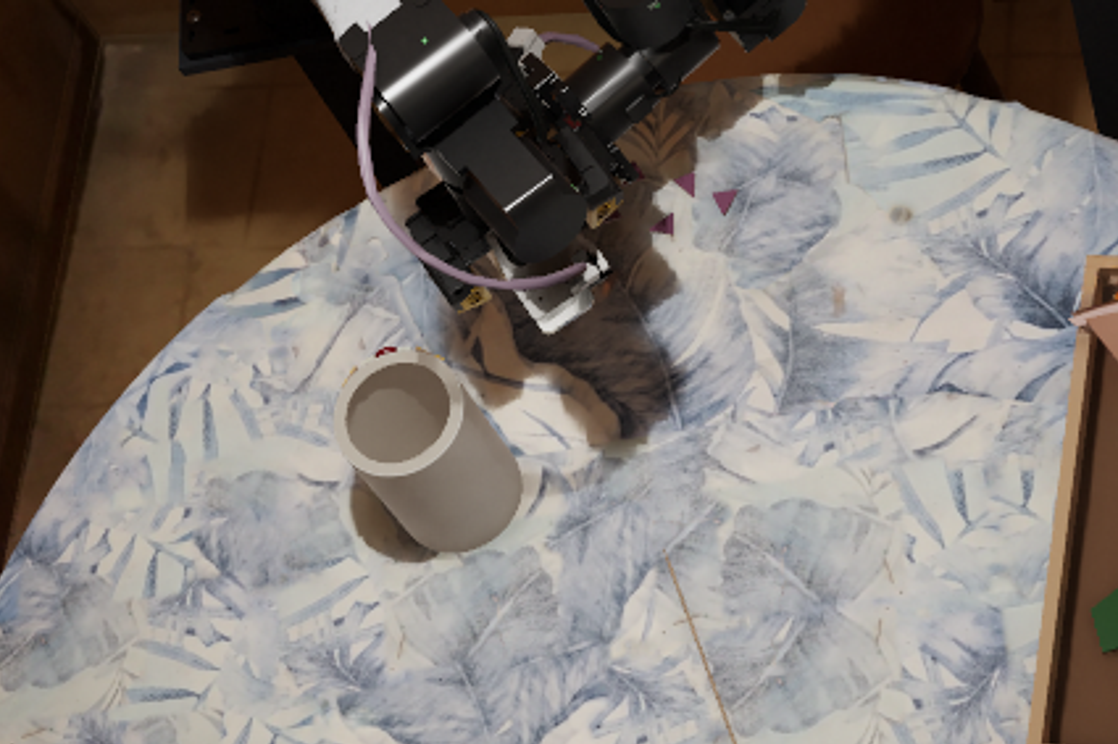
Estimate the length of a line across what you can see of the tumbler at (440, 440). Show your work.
Physical size: about 9.4 cm
Opposite edges: (373, 491), (480, 411)
Size in the image = sqrt((480 - 373)^2 + (491 - 411)^2) = 134 px
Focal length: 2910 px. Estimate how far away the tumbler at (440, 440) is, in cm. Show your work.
Distance from the camera = focal length * physical size / size in the image = 2910 * 9.4 / 134 = 204.1 cm
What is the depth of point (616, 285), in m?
2.187
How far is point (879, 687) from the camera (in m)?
2.000
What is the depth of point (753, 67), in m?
2.575
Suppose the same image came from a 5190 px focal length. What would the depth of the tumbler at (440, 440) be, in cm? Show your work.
Distance from the camera = focal length * physical size / size in the image = 5190 * 9.4 / 134 = 364.1 cm
